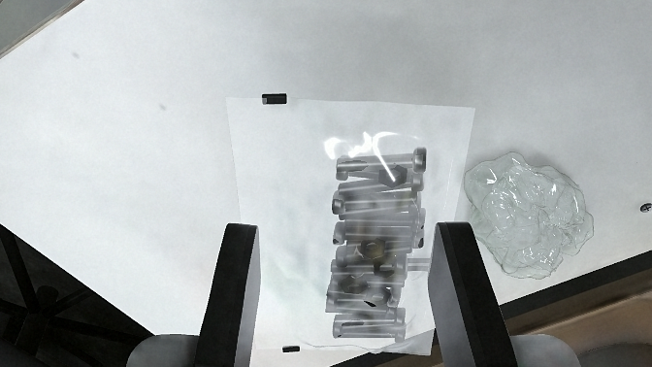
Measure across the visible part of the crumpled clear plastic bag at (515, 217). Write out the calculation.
True span ≈ 6.0 cm
Opposite edges: (482, 243), (569, 176)
Apparent span = √((569 - 482)² + (243 - 176)²) = 110 px
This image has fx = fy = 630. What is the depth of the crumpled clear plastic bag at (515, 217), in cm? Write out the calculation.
Depth = focal length × true span / apparent span = 630 × 6.0 / 110 = 34.4 cm
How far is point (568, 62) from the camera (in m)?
0.29
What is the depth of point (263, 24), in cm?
27.3
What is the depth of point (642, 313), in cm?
53.6
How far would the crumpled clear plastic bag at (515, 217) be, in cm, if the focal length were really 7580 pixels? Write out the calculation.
Depth = focal length × true span / apparent span = 7580 × 6.0 / 110 = 413.5 cm
